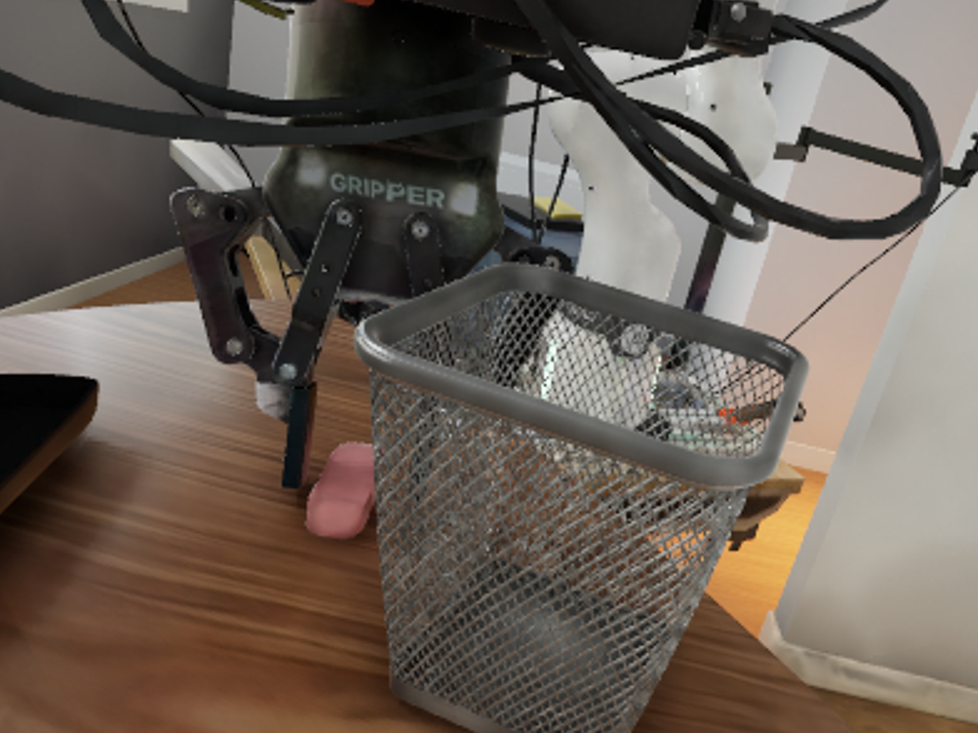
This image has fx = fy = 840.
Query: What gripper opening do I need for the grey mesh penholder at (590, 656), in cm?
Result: 8.4
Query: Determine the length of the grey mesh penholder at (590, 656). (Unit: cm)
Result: 13.5
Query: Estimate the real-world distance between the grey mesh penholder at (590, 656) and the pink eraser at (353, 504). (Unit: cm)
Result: 10.3
